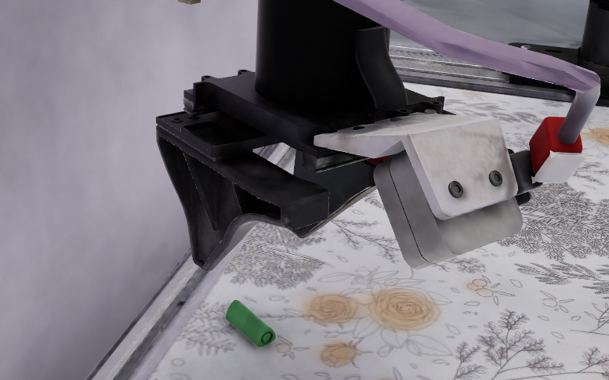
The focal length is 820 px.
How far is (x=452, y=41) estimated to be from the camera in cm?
21.7

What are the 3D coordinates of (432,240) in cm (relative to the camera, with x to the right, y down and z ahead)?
(4.4, 1.8, 28.2)

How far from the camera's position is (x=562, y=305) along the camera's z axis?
18.58 inches

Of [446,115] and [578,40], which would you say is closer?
[446,115]

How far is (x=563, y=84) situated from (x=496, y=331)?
0.249m

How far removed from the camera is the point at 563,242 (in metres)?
0.531

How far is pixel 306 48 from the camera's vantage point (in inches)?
12.84

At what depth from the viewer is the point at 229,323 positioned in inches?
17.85

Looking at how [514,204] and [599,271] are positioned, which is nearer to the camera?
[514,204]

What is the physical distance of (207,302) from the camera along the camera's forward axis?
1.542ft

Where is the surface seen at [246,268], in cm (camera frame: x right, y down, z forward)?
(-3.5, 4.8, 50.1)

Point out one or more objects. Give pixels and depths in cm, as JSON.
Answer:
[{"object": "green pen cap", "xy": [246, 324], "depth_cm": 44.0}]

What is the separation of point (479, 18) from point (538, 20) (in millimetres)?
69

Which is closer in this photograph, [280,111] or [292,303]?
[280,111]

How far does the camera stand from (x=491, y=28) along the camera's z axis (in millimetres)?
932

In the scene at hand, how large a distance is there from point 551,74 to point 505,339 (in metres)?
0.249

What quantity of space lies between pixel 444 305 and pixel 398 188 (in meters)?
0.198

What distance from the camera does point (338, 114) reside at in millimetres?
333
